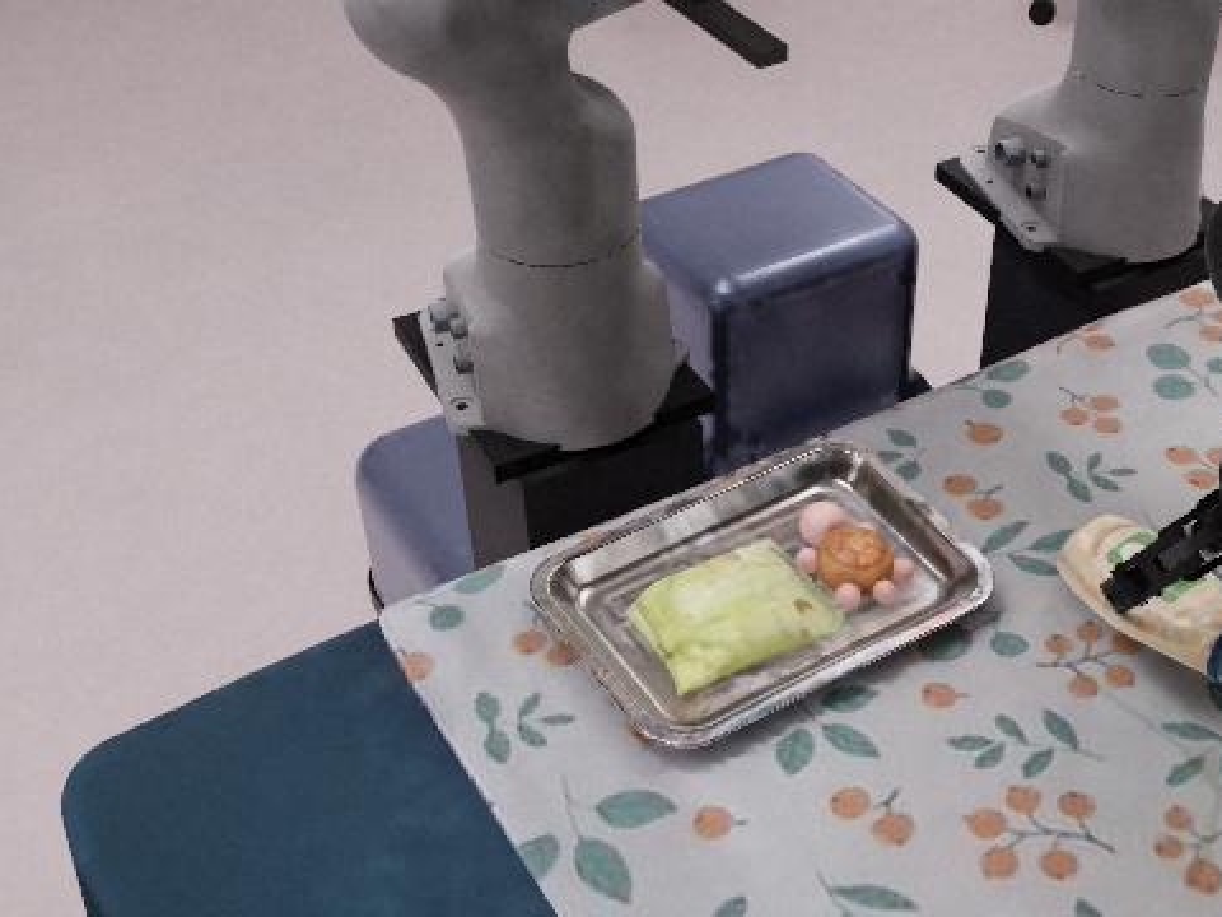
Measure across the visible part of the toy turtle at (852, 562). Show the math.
True size: about 8.4 cm
Endpoints: (801, 515), (893, 600)
Size in the image = sqrt((893 - 801)^2 + (600 - 515)^2) = 125 px
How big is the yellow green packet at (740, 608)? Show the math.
True size: about 11.3 cm
Endpoints: (652, 644), (813, 580)
Size in the image = sqrt((813 - 652)^2 + (644 - 580)^2) = 173 px
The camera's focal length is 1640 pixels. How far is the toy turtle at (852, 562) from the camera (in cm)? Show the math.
Distance = focal length * true size / size in the image = 1640 * 8.4 / 125 = 110.2 cm
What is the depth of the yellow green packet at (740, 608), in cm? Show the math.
Distance = focal length * true size / size in the image = 1640 * 11.3 / 173 = 107.1 cm
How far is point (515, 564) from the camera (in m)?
1.062
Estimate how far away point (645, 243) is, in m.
1.357
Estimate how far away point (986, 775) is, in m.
0.931
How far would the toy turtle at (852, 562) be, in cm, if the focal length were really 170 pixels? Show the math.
Distance = focal length * true size / size in the image = 170 * 8.4 / 125 = 11.4 cm
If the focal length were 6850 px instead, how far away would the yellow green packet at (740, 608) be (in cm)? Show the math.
Distance = focal length * true size / size in the image = 6850 * 11.3 / 173 = 447.4 cm
